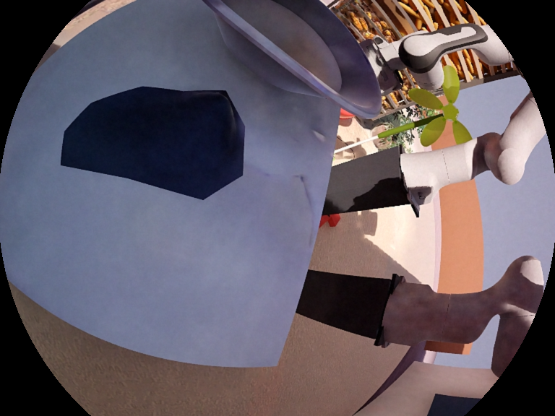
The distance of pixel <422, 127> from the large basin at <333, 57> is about 161.4 centimeters.
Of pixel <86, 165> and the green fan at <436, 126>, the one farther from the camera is the green fan at <436, 126>.
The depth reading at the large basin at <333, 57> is 32.1 centimeters.
